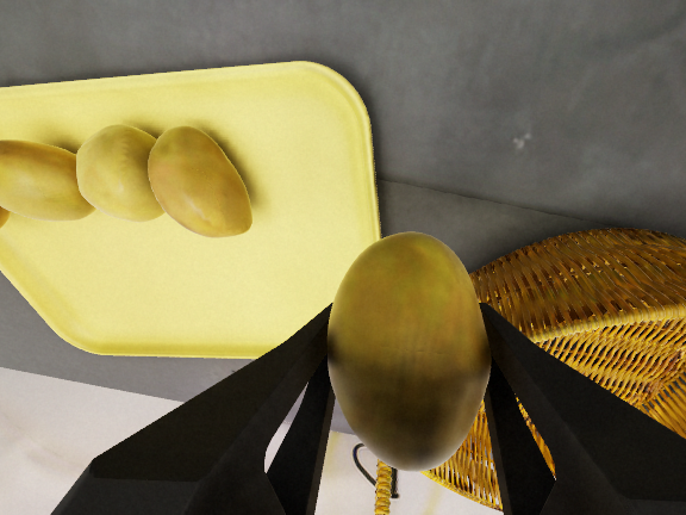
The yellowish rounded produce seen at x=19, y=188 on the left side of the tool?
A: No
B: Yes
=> B: Yes
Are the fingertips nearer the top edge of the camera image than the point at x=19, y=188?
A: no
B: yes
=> A: no
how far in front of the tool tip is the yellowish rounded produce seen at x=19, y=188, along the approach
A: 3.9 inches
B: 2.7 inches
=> B: 2.7 inches
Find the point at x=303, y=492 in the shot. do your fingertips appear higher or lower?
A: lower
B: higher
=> B: higher
